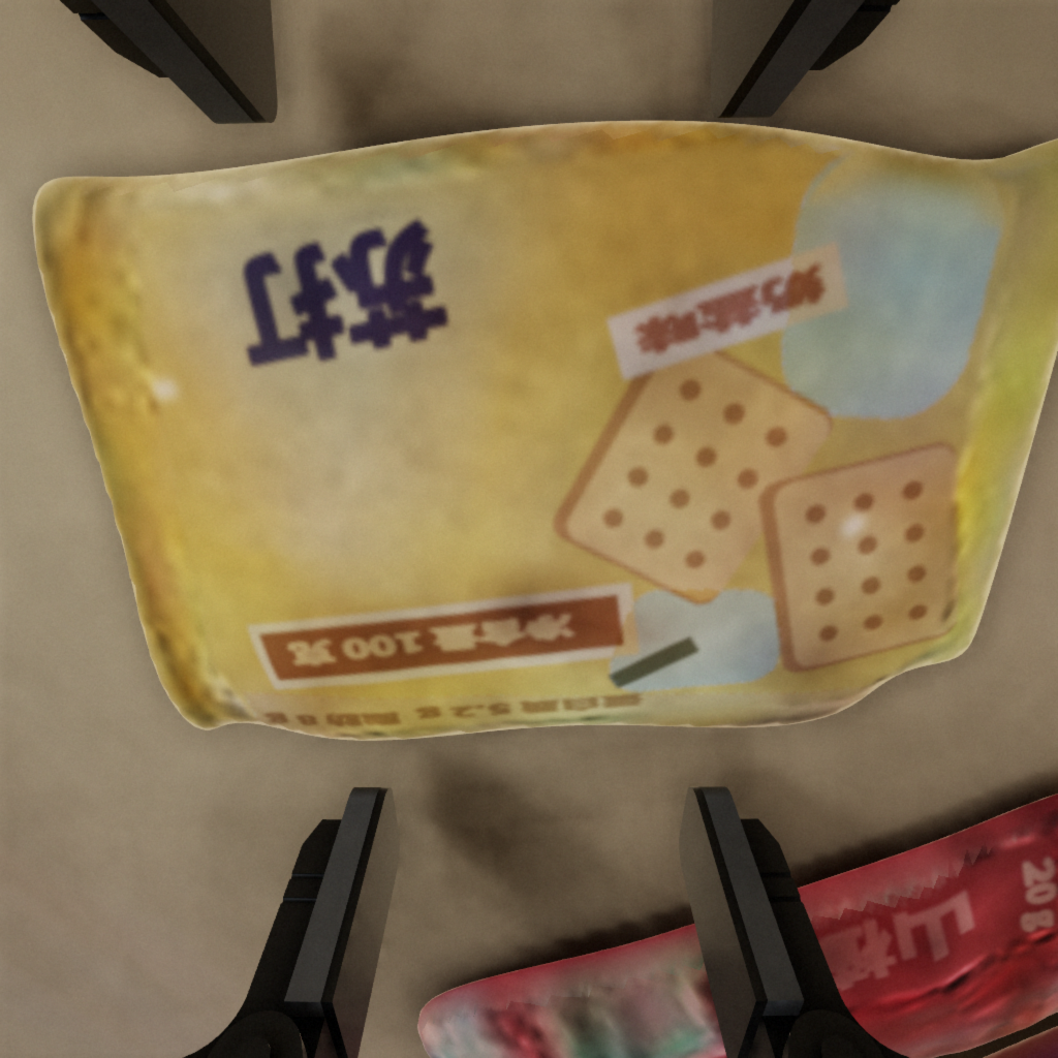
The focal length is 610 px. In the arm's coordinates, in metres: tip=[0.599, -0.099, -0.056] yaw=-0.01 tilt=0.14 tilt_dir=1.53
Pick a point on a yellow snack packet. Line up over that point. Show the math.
Yellow snack packet: pixel (254, 381)
Spot straight below the gripper: (538, 767)
Error right in the image ≈ -0.040 m
Error up in the image ≈ 0.086 m
Image right, in the arm's axes = (cos(yaw), sin(yaw)) = (cos(-0.01), sin(-0.01)) = (1.000, -0.010)
Image up, in the arm's axes = (-sin(yaw), cos(yaw)) = (0.010, 1.000)
Move = error right · image right + error up · image up = -0.040 · (1.000, -0.010) + 0.086 · (0.010, 1.000) = (-0.039, 0.086) m
Goal = tip + move = (0.599, -0.099) + (-0.039, 0.086) = (0.560, -0.013) m
Length of the move = √((-0.039)² + 0.086²) = 0.094 m
Lined up before moving (within 0.02 m)? 0.094 ≥ 0.02, so no
